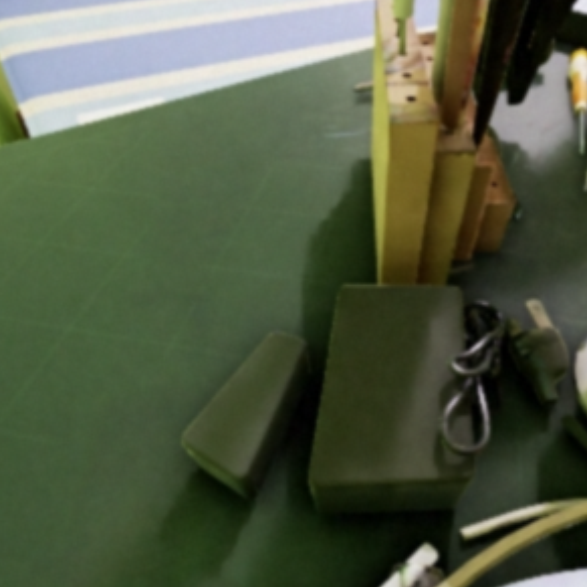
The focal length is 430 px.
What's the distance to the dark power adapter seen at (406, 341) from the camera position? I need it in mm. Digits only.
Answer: 145
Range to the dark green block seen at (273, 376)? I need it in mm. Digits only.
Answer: 152
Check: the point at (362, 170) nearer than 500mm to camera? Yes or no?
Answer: yes
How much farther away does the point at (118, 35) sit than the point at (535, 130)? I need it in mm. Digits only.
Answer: 925
